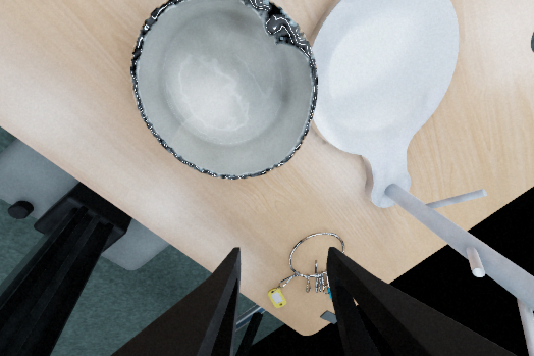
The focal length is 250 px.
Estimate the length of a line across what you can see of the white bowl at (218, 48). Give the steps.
Physical size ≈ 12.5 cm
Edges: (131, 83), (317, 83)
Apparent size = 317 − 131 = 186 px
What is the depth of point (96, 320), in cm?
113.1
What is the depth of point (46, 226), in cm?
57.7
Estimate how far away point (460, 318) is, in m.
1.029
